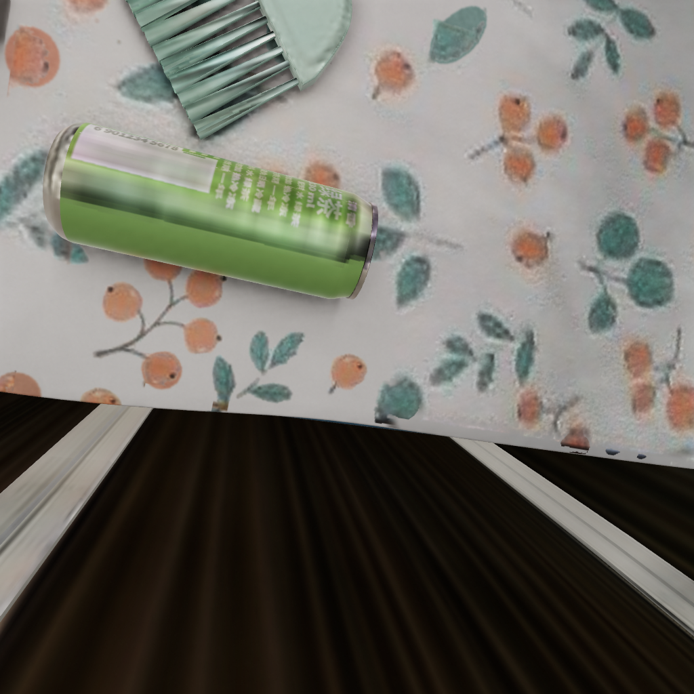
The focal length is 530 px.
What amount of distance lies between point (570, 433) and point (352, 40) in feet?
0.924

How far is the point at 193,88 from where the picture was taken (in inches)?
10.92

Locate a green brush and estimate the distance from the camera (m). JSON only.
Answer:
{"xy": [314, 37], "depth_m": 0.282}

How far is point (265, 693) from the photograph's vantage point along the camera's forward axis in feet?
0.741

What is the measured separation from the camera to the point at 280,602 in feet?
0.966

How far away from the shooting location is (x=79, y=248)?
28.6 cm

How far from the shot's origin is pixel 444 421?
34.0 centimetres

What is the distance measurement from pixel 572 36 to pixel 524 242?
12.7 centimetres

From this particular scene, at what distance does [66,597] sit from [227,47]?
28.8 centimetres

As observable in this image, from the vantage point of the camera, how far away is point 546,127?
32.6 centimetres

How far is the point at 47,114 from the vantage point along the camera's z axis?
275 millimetres

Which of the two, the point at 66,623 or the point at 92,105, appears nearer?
the point at 66,623

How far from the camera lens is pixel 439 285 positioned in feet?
1.073

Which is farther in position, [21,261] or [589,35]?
[589,35]

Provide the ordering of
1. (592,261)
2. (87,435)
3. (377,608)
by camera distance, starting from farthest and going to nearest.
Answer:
(87,435) → (592,261) → (377,608)

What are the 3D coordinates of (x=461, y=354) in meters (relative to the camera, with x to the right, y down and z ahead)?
(0.073, 0.005, 0.336)

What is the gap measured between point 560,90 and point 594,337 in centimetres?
15.7

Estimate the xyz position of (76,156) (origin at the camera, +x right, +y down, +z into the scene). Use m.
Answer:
(-0.118, -0.083, 0.230)

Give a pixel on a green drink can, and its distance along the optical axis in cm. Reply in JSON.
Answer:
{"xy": [143, 188], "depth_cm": 23.6}
